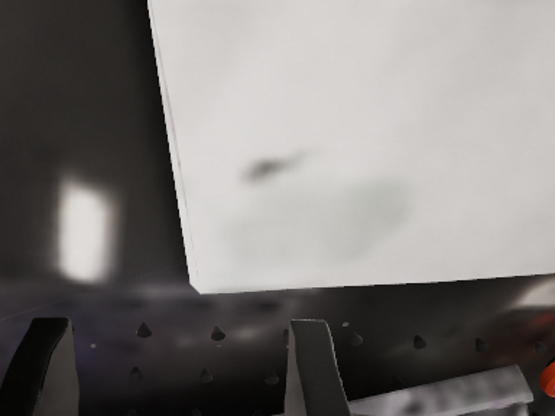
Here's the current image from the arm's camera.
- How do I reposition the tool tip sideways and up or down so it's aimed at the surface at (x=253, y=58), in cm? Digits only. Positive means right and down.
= [1.7, -5.0]
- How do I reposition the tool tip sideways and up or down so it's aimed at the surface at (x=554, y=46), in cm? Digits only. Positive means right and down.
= [9.9, -5.1]
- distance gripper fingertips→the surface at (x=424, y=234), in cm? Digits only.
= 12.3
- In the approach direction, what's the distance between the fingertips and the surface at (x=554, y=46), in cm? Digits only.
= 7.0
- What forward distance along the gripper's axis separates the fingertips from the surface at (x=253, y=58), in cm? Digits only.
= 6.2
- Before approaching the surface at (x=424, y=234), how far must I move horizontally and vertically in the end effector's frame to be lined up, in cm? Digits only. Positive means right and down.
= [7.9, 1.6]
